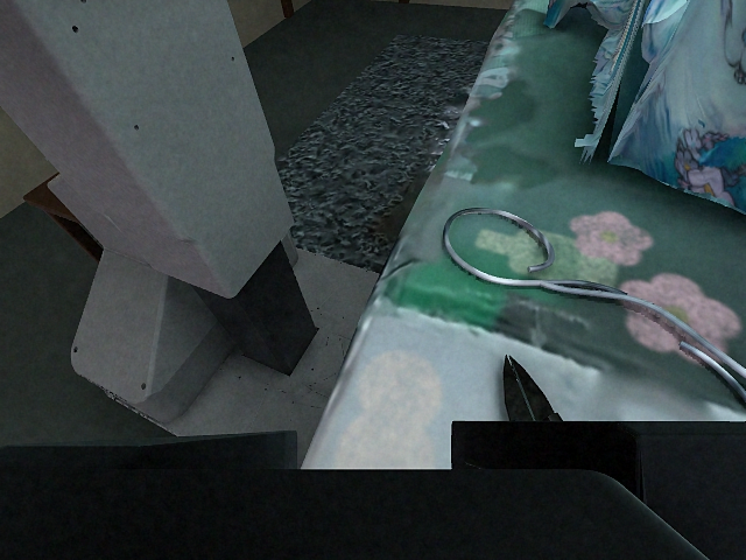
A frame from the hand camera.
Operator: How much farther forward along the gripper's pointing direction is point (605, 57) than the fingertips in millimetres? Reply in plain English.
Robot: Close to 219 millimeters.
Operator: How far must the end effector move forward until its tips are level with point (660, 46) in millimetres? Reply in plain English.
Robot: Point (660, 46) is 99 millimeters ahead.
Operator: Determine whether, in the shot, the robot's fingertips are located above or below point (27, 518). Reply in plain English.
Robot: The robot's fingertips appear above point (27, 518) in the shot.
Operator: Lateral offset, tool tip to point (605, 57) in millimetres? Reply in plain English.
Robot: From here, 197 millimeters to the right.
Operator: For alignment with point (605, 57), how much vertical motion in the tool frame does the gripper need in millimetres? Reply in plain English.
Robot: Offset is 234 millimeters up.
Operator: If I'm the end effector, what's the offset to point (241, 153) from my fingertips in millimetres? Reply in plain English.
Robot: Head 157 millimeters to the left, 193 millimeters up and 349 millimeters forward.
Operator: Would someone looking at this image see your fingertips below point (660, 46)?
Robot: Yes.
